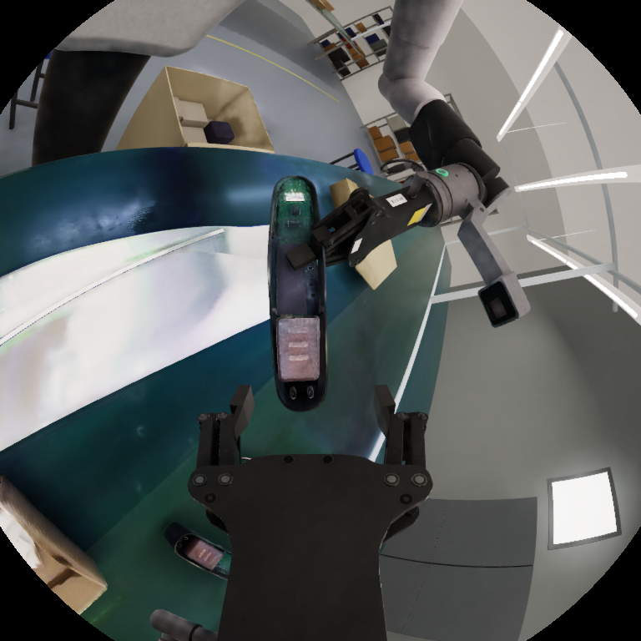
to reach the long white strip near <40, 316> do the jaws go right? (yes/no) No.
What would it take, sideways and vertically, for the arm to point at the spot at <47, 276>? Roughly is fine. Left by 27 cm, up by 8 cm.
Should the end effector go left or right so it's aligned with the spot at <220, 261>? Left.
What vertical correction in the tool frame aligns the tool tip with the long white strip near <40, 316>? Roughly is fine. Up by 4 cm.
Quick check: fingertips to the spot at <433, 142>, along the approach axis, how far? Roughly is fine. Approx. 24 cm.
Going 3.9 cm along the direction the fingers point: short of the long white strip near <40, 316> still? (yes/no) No.
distance from fingertips to the large white sheet near <139, 330>? Roughly is fine. Approx. 23 cm.
